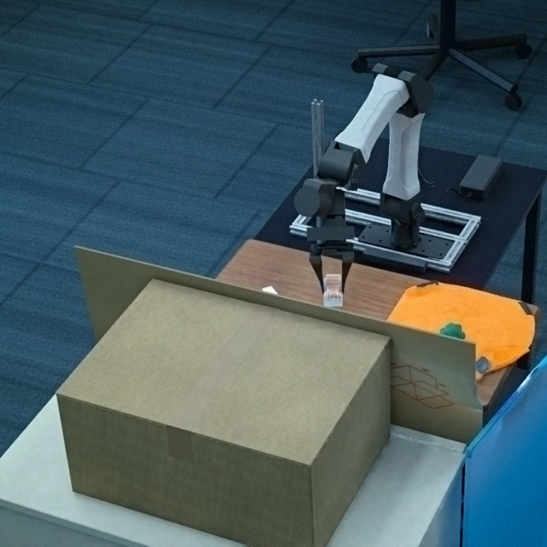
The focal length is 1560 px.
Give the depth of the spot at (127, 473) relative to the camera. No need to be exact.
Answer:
2.8 metres
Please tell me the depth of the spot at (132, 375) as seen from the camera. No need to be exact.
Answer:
2.8 metres
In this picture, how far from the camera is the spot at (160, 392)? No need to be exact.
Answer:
2.8 metres
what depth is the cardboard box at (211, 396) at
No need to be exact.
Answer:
2.8 metres
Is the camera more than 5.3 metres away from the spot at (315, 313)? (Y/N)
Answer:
N
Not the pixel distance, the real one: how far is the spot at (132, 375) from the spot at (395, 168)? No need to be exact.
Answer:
0.8 metres
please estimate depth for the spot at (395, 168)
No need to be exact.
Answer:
3.3 metres
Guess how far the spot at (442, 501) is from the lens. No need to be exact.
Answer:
2.9 metres
